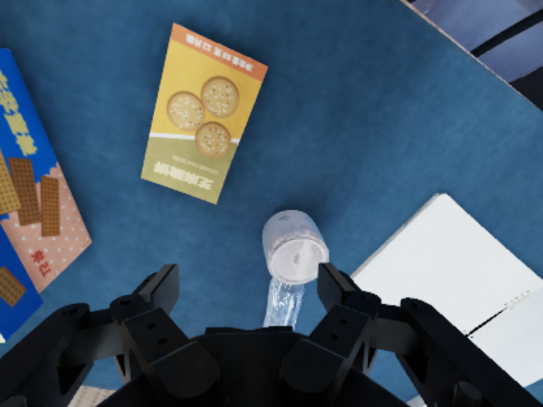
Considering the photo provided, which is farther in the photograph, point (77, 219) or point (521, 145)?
point (521, 145)

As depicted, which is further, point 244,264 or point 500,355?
point 500,355

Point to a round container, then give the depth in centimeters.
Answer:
[298, 260], 26.9 centimeters

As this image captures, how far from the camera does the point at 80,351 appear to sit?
84 millimetres

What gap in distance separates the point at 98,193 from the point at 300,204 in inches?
9.73

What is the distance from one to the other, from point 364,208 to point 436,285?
0.672 feet

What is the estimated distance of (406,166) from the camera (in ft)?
1.00

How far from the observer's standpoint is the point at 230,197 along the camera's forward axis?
294 millimetres

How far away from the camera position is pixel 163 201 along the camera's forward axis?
28.6 centimetres

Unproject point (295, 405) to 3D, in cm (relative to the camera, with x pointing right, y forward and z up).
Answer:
(0.5, 5.2, -4.4)

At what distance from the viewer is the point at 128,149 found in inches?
10.03

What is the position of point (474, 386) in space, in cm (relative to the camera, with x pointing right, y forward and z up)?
(5.1, 6.3, -4.7)

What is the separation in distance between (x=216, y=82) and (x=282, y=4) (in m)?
0.09

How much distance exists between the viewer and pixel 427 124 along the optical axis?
0.938 feet

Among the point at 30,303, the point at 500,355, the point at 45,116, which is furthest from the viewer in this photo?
the point at 500,355

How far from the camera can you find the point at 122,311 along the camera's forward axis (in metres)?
0.09

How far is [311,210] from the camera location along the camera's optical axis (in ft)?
1.04

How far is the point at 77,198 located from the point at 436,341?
0.35m
